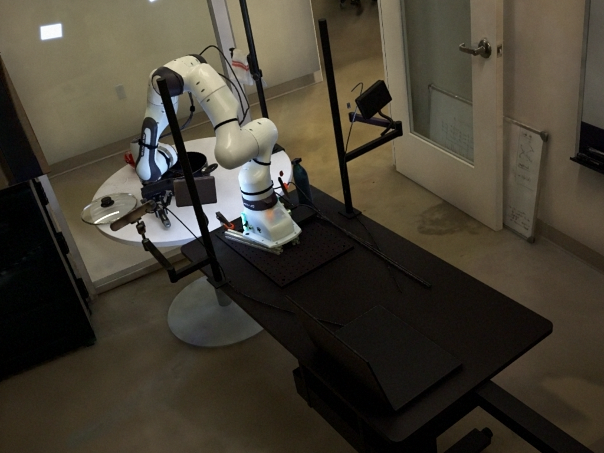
### how far is it the laptop computer at (x=359, y=352) to the glass pot lid at (x=103, y=213)
Straight-line distance, the laptop computer at (x=359, y=352) to the glass pot lid at (x=103, y=213): 1.46 meters.

### How far into the scene is the laptop computer at (x=359, y=352), counting from the camera?
From the lens, the laptop computer at (x=359, y=352) is about 1.88 meters away.

### Distance from the spot at pixel (x=531, y=223) to the spot at pixel (x=334, y=442)?
The spot at pixel (x=531, y=223) lies at a distance from the spot at pixel (x=334, y=442) of about 1.56 meters.

### Report the depth value at the glass pot lid at (x=103, y=213).
In this image, the depth of the glass pot lid at (x=103, y=213) is roughly 2.86 meters.

### What's the straight distance from the spot at pixel (x=125, y=412) over to the spot at pixel (x=501, y=436)?
As the crow flies, the spot at pixel (x=125, y=412) to the spot at pixel (x=501, y=436) is 1.56 meters.

### Between the spot at pixel (x=125, y=412) and the spot at pixel (x=531, y=223), which is further from where the shot was taken?
As for the spot at pixel (x=531, y=223) and the spot at pixel (x=125, y=412), the farther away is the spot at pixel (x=531, y=223).

### From where this photo was taken, how far away is the spot at pixel (x=10, y=90)?
The depth of the spot at pixel (x=10, y=90) is 2.66 meters.

